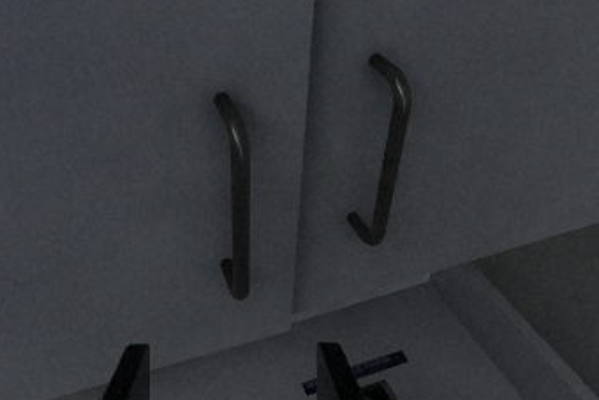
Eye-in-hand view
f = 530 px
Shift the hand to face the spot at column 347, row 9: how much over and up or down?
It needs 50mm right and 121mm up.
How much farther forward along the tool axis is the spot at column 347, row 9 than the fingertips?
About 83mm, forward only.
